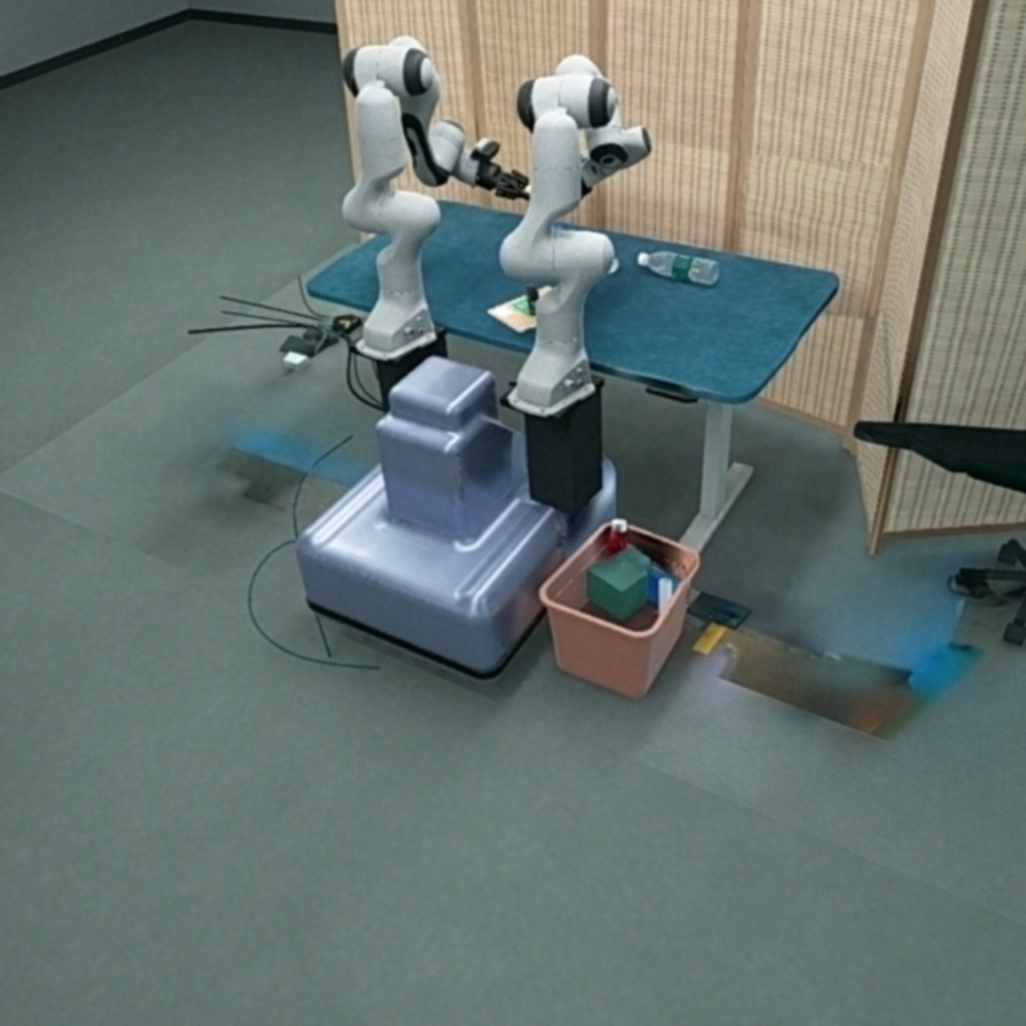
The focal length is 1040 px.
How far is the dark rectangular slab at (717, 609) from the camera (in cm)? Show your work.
Real size ~ 15.3 cm
Opposite edges: (692, 601), (743, 619)
Apparent size = sqrt((743 - 692)**2 + (619 - 601)**2) = 54 px
Depth = focal length * real size / apparent size = 1040 * 15.3 / 54 = 294.7 cm
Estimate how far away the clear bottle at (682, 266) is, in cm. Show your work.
Real size ~ 21.9 cm
Opposite edges: (644, 259), (718, 274)
Apparent size = sqrt((718 - 644)**2 + (274 - 259)**2) = 76 px
Depth = focal length * real size / apparent size = 1040 * 21.9 / 76 = 299.7 cm
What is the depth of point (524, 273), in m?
2.33
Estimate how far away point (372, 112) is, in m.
2.39
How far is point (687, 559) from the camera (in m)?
2.73
